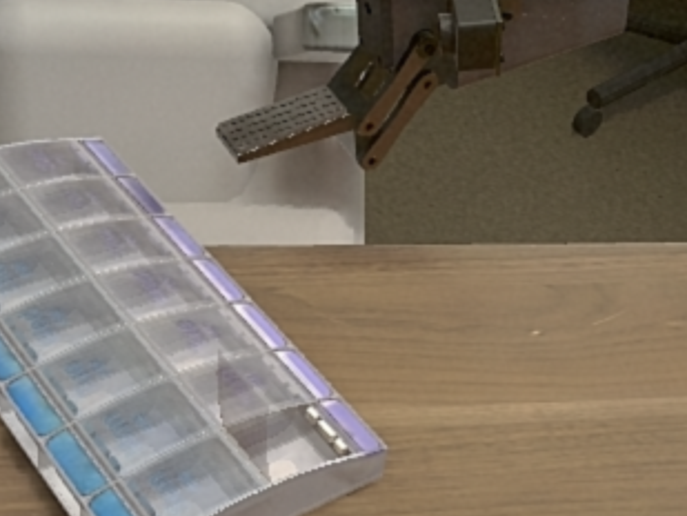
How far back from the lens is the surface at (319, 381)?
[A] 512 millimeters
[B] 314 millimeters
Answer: [A] 512 millimeters
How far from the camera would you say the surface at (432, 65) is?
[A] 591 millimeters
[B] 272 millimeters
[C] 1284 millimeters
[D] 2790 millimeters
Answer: [A] 591 millimeters
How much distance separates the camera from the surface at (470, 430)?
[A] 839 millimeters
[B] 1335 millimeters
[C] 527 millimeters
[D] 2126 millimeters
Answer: [C] 527 millimeters
